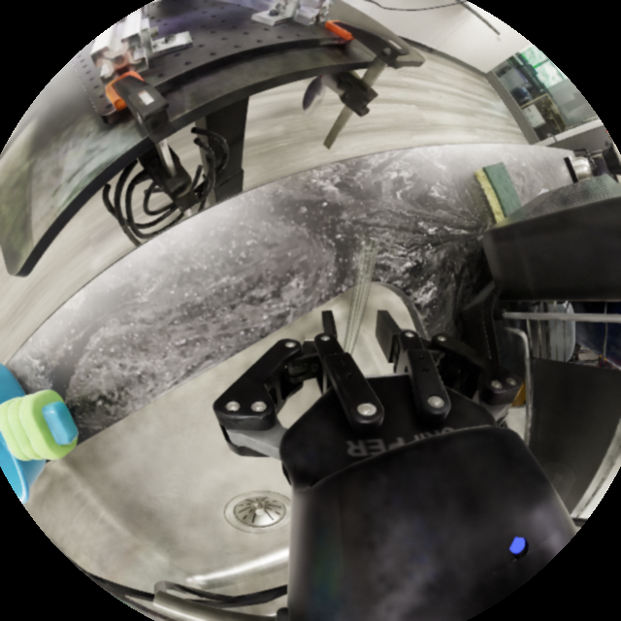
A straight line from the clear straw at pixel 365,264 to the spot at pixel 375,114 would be one hundred sixty-nine centimetres long.
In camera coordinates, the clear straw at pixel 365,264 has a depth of twelve centimetres.
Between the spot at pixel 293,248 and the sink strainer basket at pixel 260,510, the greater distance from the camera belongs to the sink strainer basket at pixel 260,510.
